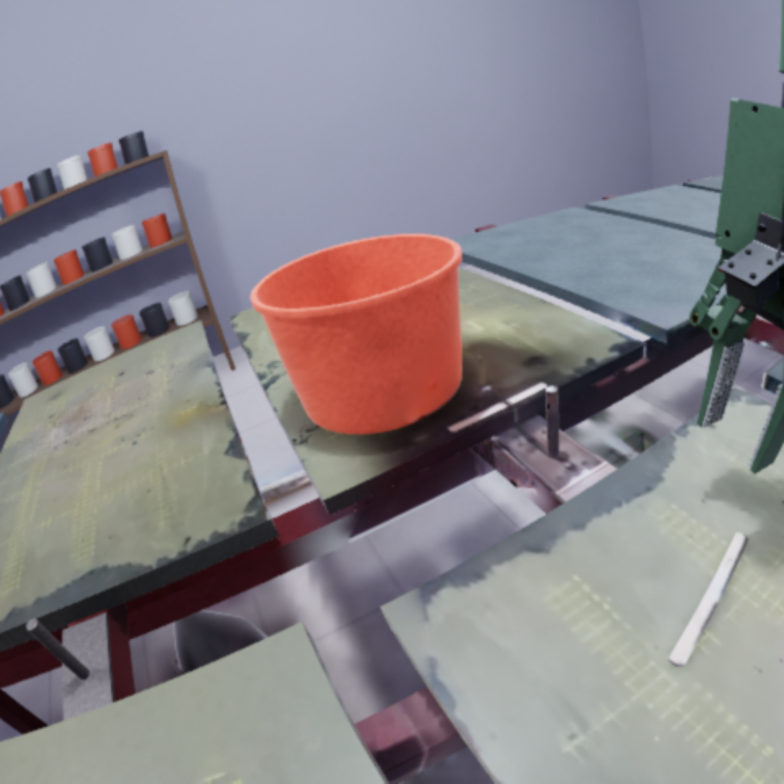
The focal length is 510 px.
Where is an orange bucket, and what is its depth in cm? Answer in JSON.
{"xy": [374, 363], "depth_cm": 45.7}
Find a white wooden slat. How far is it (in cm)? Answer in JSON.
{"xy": [726, 569], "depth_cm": 30.2}
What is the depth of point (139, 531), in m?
0.42
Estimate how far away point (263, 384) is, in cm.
64.1
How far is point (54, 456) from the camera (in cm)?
56.7
